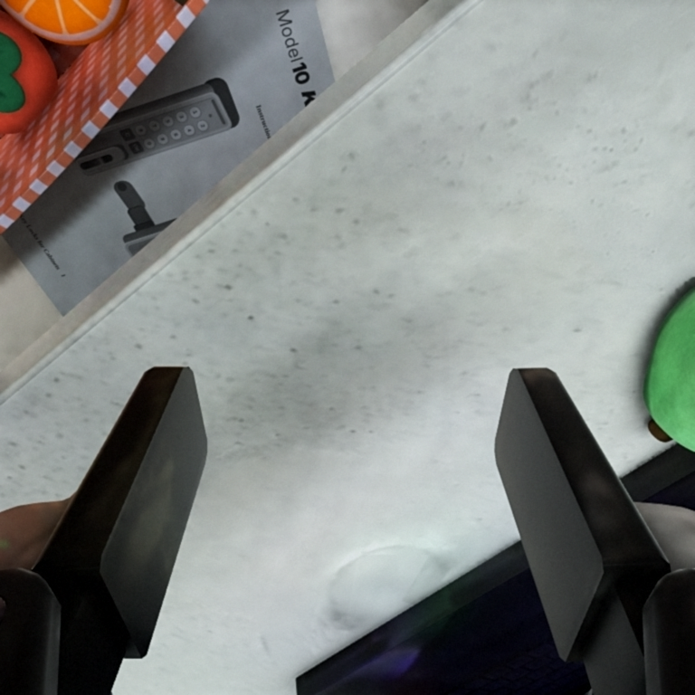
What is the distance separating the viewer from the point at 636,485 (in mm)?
261

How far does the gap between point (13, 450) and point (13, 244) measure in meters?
0.167

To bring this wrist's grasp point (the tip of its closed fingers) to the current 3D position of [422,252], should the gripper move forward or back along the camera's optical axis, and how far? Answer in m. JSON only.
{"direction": "forward", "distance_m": 0.078}

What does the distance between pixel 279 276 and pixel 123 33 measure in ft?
0.437

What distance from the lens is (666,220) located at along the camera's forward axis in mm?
179

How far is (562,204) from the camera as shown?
0.554ft

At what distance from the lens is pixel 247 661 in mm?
327

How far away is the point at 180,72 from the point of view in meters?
0.264

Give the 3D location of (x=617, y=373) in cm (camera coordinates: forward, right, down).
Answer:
(22.2, 12.0, 1.1)

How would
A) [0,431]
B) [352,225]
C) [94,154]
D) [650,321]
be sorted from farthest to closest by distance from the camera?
[94,154] > [650,321] > [0,431] > [352,225]

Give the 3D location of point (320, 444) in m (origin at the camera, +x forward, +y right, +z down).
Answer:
(0.218, -0.012, 0.042)

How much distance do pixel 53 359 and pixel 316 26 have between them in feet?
0.695

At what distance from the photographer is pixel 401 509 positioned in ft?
0.839

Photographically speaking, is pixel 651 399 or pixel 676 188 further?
pixel 651 399

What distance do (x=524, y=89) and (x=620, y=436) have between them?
180mm

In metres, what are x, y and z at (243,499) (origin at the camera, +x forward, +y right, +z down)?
(0.232, -0.048, 0.071)

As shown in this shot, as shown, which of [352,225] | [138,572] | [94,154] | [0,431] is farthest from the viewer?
[94,154]

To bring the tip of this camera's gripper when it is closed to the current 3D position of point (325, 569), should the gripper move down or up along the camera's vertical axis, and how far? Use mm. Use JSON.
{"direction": "down", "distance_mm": 114}

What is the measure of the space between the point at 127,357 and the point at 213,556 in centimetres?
12.9

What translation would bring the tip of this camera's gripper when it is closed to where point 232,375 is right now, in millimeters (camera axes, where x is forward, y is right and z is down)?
(96, -44, 2)

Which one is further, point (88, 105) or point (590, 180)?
point (88, 105)

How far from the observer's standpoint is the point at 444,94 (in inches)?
5.61

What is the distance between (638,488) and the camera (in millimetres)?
260

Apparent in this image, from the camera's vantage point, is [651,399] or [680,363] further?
[651,399]

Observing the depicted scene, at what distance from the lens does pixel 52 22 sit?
20.9 centimetres

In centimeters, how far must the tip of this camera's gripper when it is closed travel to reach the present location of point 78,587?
5.1

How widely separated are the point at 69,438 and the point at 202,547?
9.1 centimetres
